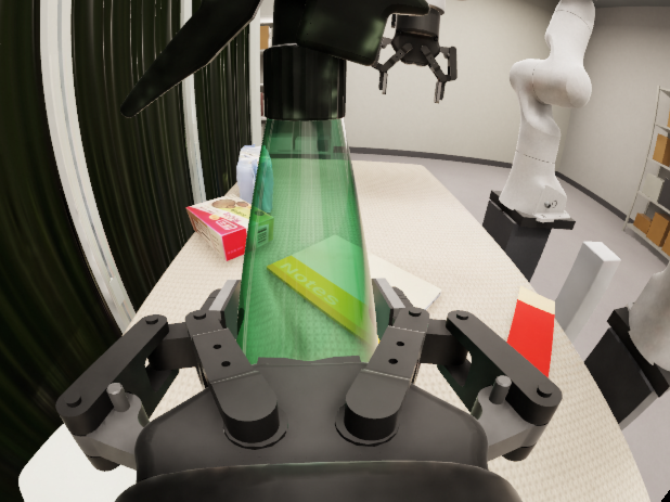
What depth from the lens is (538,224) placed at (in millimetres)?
631

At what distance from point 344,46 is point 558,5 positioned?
0.847 m

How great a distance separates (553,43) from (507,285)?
565 mm

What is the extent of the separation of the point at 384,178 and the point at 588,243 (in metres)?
0.577

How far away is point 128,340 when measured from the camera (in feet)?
0.267

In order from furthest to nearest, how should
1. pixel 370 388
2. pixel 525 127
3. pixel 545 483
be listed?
1. pixel 525 127
2. pixel 545 483
3. pixel 370 388

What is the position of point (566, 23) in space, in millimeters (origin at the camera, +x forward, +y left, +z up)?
(407, -556, 513)

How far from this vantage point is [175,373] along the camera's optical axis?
100mm

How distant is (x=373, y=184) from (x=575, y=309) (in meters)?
0.609

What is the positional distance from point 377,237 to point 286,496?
530 mm

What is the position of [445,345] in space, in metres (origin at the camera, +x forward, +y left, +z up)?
(0.106, -0.042, -0.036)

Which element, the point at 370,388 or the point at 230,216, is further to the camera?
the point at 230,216

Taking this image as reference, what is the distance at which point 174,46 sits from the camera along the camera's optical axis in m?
0.066

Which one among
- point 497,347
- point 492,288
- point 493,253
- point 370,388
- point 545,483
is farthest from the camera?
point 493,253

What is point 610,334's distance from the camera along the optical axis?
0.332m

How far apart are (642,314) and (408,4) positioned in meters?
0.531

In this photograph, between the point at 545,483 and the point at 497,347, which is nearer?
the point at 497,347

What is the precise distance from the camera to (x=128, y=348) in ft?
0.254

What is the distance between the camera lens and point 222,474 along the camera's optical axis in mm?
25

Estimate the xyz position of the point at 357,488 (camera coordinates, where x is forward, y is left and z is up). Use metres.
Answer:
(0.023, -0.003, -0.023)

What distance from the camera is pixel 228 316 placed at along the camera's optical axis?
11.8 centimetres

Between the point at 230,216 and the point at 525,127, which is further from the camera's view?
the point at 525,127

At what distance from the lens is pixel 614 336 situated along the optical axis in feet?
1.063
